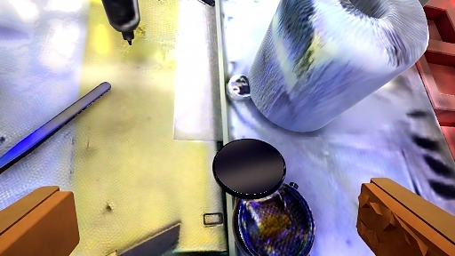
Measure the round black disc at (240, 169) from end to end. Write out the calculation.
Physical span ≈ 4.3 cm
Endpoints: (212, 169), (285, 169)
Apparent span = 285 − 212 = 73 px
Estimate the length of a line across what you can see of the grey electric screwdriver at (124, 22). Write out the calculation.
Physical span ≈ 2.4 cm
Endpoints: (108, 22), (139, 22)
Apparent span = 139 − 108 = 31 px
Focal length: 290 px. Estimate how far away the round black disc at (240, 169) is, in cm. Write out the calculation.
Distance = focal length × physical span / apparent span = 290 × 4.3 / 73 = 17.1 cm
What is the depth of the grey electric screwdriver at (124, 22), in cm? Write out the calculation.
Distance = focal length × physical span / apparent span = 290 × 2.4 / 31 = 22.5 cm
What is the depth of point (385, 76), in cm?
13.5
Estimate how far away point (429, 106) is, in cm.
25.2
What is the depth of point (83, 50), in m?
0.272
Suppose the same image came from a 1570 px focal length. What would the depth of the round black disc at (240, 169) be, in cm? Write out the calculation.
Distance = focal length × physical span / apparent span = 1570 × 4.3 / 73 = 92.5 cm
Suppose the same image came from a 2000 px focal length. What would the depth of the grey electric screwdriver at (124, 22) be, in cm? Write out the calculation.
Distance = focal length × physical span / apparent span = 2000 × 2.4 / 31 = 154.8 cm
